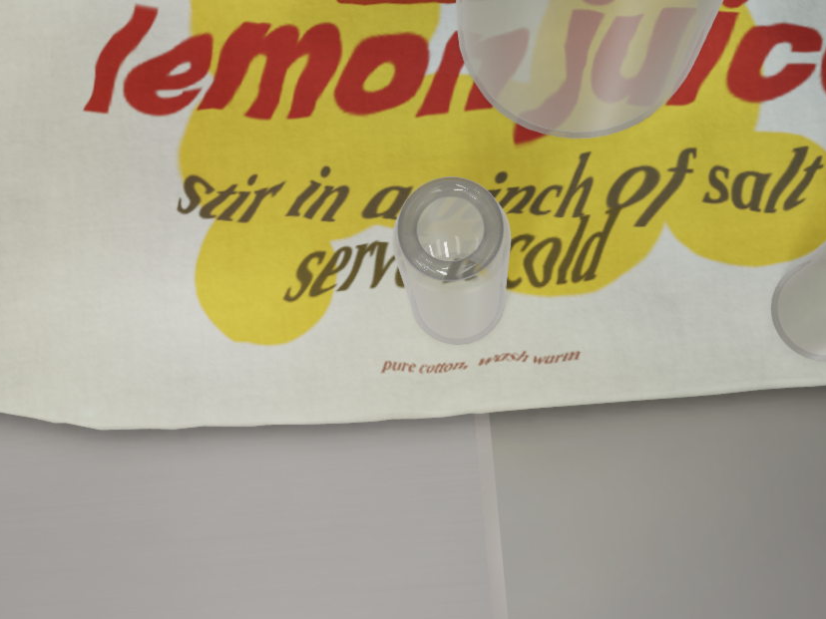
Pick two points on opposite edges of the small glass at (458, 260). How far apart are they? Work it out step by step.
Actual size: about 3.8 cm
Opposite edges: (396, 260), (508, 260)
Size in the image = 508 - 396 = 112 px
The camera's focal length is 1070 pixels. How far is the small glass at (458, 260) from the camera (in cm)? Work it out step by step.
Depth = focal length * actual size / size in the image = 1070 * 3.8 / 112 = 36.3 cm
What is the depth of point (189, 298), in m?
0.474
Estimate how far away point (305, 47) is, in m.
0.481
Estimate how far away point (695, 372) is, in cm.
45.1
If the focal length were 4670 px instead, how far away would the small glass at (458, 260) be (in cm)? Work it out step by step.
Depth = focal length * actual size / size in the image = 4670 * 3.8 / 112 = 158.4 cm
